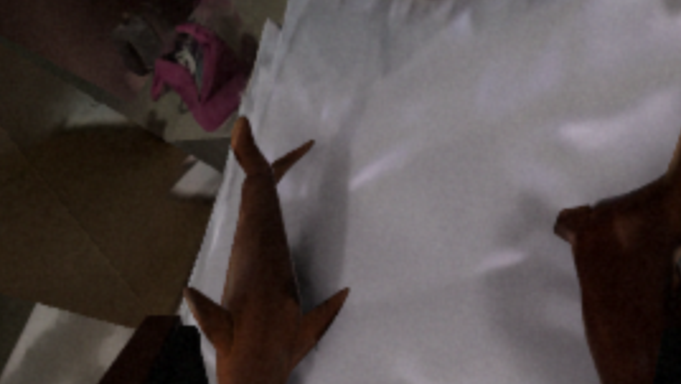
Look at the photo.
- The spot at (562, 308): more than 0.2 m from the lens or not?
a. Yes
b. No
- a
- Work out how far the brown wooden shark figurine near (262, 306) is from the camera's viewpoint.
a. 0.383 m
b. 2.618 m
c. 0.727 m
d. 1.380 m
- a
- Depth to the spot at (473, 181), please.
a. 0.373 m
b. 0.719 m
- a
